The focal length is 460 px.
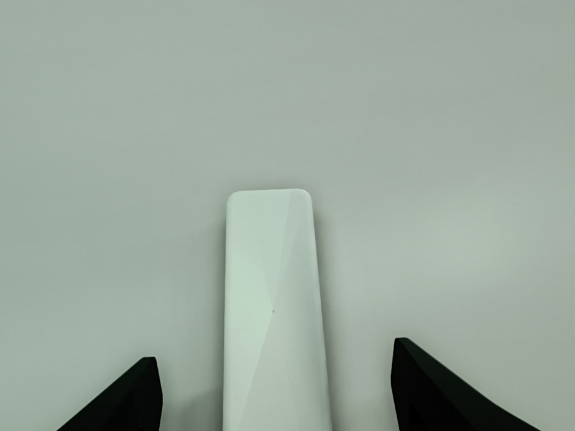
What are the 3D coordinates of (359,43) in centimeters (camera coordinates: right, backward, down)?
(2.9, -18.5, -6.9)

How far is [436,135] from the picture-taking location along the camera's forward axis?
0.533 feet

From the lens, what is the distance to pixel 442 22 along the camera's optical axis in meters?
0.192

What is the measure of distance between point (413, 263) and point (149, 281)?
78 mm

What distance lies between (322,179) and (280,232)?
0.032 meters

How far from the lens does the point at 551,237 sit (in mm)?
143

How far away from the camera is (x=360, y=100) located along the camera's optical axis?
0.170 m

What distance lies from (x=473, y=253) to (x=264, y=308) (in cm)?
6.7

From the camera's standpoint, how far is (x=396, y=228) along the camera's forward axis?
0.473 ft

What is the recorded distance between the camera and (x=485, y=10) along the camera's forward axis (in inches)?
7.70

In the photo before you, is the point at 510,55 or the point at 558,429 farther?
the point at 510,55

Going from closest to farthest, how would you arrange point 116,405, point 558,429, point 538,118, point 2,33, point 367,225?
point 116,405
point 558,429
point 367,225
point 538,118
point 2,33

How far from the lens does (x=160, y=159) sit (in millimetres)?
157

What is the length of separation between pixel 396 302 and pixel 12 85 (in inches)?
6.20

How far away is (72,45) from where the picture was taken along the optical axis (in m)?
0.184

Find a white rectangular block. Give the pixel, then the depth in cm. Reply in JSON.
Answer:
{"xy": [283, 318], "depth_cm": 11.7}

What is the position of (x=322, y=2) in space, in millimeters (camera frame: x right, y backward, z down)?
(15, -198, -91)

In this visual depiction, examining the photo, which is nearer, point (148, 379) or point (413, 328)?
point (148, 379)
